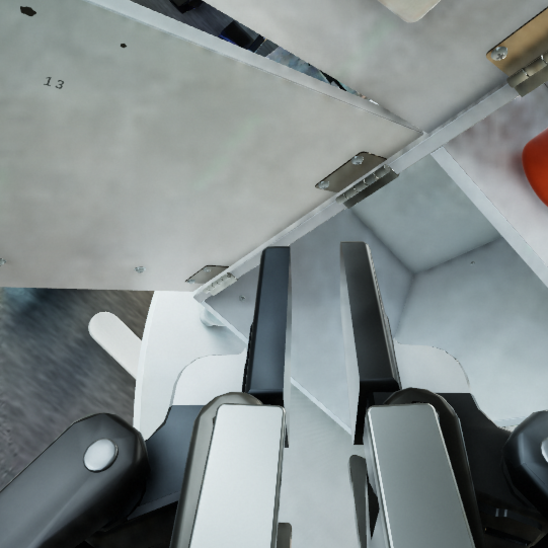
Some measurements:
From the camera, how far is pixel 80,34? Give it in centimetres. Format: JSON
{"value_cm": 16.3}

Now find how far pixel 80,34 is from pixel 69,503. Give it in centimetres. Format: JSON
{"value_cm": 15.6}

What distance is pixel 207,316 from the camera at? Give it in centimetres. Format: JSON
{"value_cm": 52.1}

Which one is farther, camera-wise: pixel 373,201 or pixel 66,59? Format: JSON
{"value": "pixel 373,201"}

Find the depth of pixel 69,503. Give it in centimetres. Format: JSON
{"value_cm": 6.5}

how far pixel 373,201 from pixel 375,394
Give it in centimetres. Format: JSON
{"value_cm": 58.4}

